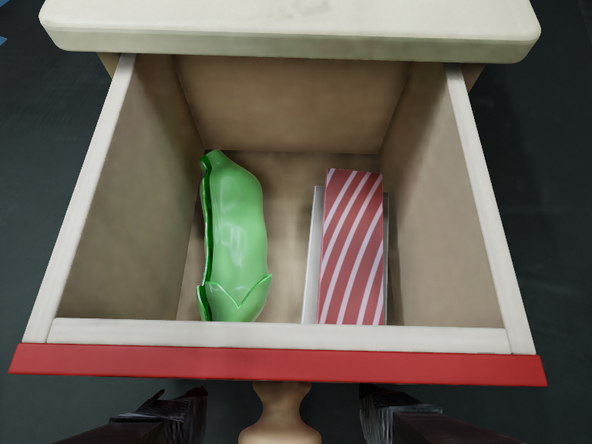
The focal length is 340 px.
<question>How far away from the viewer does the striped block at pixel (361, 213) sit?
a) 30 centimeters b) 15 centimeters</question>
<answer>b) 15 centimeters</answer>
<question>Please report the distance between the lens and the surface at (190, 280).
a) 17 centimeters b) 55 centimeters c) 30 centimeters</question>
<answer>a) 17 centimeters</answer>
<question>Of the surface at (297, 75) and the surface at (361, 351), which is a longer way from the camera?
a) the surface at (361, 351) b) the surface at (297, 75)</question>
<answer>b) the surface at (297, 75)</answer>
